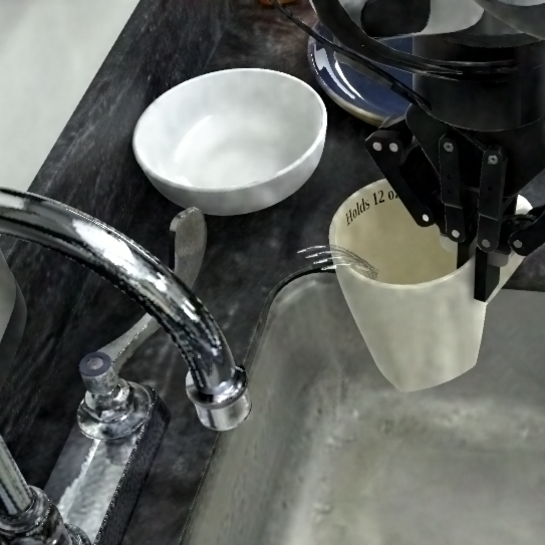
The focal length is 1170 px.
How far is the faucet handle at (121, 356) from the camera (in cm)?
70.5
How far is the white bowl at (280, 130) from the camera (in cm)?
83.9
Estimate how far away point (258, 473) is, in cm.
78.3
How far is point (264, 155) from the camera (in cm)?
87.5
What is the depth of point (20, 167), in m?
0.706
